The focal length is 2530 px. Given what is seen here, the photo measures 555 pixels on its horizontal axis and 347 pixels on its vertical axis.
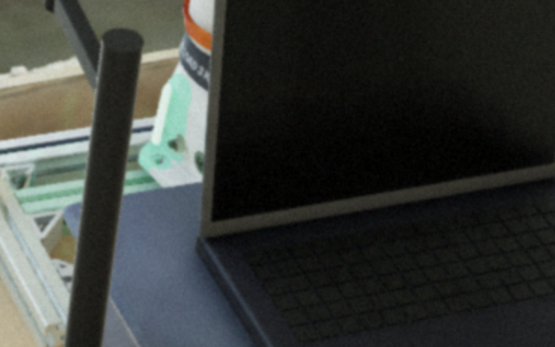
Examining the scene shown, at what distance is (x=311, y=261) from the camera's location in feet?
6.995

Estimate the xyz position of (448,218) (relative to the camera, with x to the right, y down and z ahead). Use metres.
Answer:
(0.148, 0.038, 2.206)

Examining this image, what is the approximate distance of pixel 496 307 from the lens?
2119 mm

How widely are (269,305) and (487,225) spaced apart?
0.768 feet

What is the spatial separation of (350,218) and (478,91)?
0.509 ft

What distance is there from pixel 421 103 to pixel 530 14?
12.0cm

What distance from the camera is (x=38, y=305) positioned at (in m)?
2.298

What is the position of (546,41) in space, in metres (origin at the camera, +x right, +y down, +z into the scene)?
(0.232, -0.114, 2.194)

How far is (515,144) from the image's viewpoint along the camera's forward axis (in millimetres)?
2235

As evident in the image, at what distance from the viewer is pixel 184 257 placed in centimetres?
215.3

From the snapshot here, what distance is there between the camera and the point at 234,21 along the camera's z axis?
204.4 cm

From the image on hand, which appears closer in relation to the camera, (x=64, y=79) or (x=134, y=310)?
(x=134, y=310)

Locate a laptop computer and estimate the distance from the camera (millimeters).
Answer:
[343, 255], 2144 millimeters

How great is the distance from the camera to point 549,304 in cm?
213.2

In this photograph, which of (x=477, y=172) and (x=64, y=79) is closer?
(x=477, y=172)

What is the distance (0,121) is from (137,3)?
0.490m

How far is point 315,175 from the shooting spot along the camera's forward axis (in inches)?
84.89
